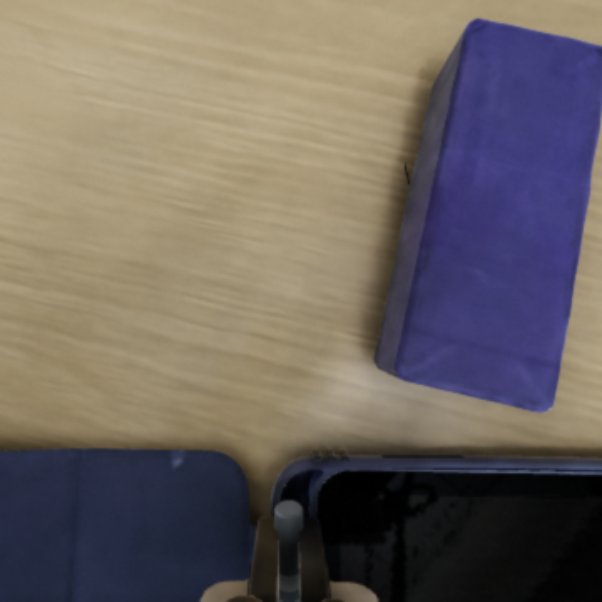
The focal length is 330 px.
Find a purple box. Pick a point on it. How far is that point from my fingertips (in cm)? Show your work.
Where the fingertips would meet: at (288, 548), depth ≈ 11.2 cm
Purple box: at (489, 101), depth ≈ 10.9 cm
Forward = object depth − fingertip depth = 10.9 − 11.2 = -0.3 cm
Right of the fingertips ≈ 6.5 cm
Down from the fingertips ≈ -14.9 cm
Total distance = √(forward² + right² + down²) = √((-0.3)² + 6.5² + (-14.9)²) = 16.3 cm
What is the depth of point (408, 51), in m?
0.14
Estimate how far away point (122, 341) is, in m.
0.13
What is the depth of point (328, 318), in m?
0.13
